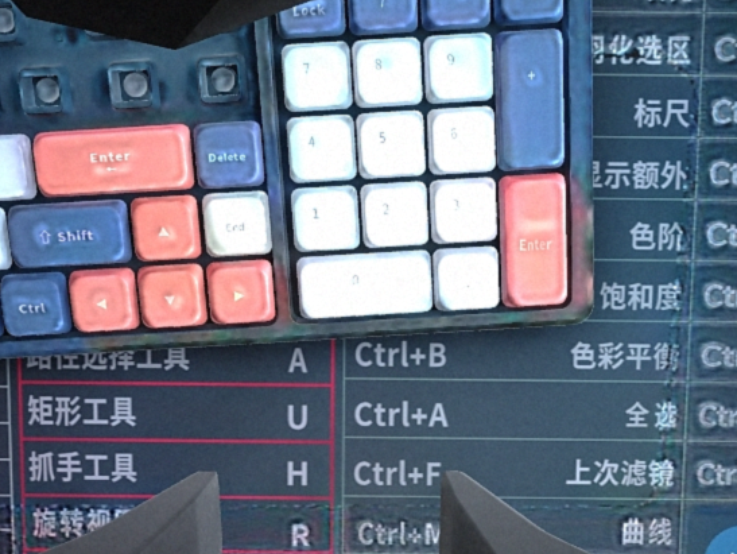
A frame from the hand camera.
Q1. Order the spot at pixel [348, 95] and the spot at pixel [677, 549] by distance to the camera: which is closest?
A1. The spot at pixel [348, 95]

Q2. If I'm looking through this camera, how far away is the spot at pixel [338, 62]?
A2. 24 cm

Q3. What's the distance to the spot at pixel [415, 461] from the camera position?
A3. 28 cm

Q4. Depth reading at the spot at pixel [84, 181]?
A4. 25 cm

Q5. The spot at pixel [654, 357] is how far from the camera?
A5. 28 cm

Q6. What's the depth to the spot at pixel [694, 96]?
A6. 27 cm

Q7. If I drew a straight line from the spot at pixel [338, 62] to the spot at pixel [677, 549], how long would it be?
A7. 18 cm

